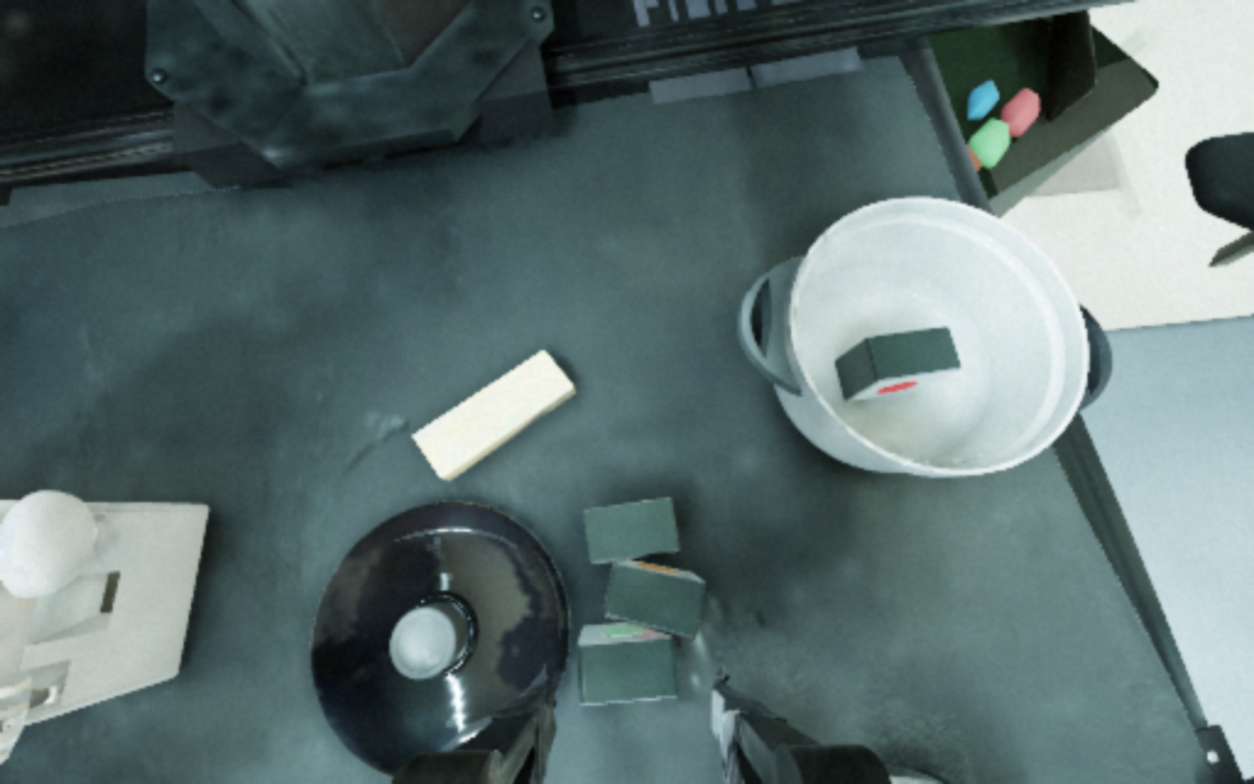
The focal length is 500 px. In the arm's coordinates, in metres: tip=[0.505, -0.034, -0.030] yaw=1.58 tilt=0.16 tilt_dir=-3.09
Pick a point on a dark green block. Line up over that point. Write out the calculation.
Dark green block: at (623, 677)
Where the gripper would land: (634, 692)
Gap right in the image ≈ -0.004 m
Gap up in the image ≈ 0.005 m
Image right, in the arm's axes = (cos(yaw), sin(yaw)) = (cos(1.58), sin(1.58)) = (-0.009, 1.000)
Image up, in the arm's axes = (-sin(yaw), cos(yaw)) = (-1.000, -0.009)
Move = gap right × image right + gap up × image up = -0.004 × (-0.009, 1.000) + 0.005 × (-1.000, -0.009) = (-0.005, -0.004) m
Goal = tip + move = (0.505, -0.034) + (-0.005, -0.004) = (0.500, -0.038) m
Length of the move = √((-0.005)² + (-0.004)²) = 0.006 m
Lined up before the move (within 0.02 m)? 0.006 < 0.02, so yes
